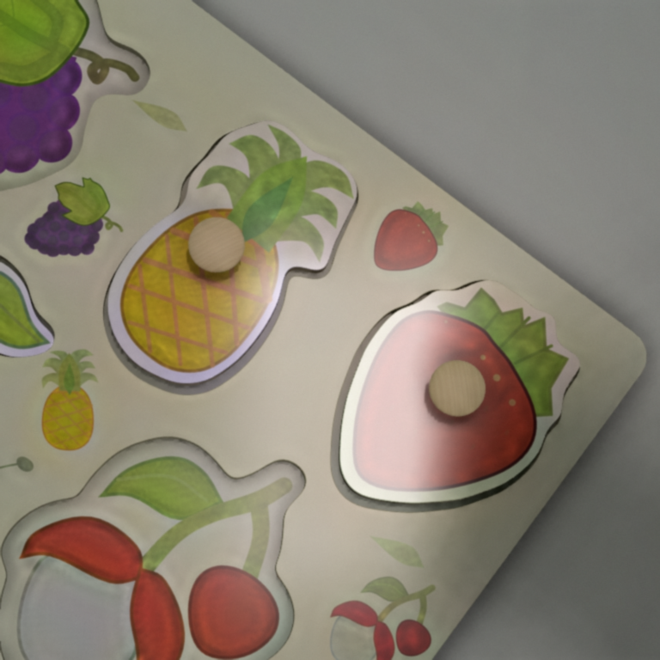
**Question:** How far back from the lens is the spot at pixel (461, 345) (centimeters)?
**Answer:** 43.1

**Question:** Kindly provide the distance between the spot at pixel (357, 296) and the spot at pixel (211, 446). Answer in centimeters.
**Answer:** 4.9

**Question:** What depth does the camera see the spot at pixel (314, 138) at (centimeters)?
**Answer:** 43.8

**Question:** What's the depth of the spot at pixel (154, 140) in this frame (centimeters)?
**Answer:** 43.5

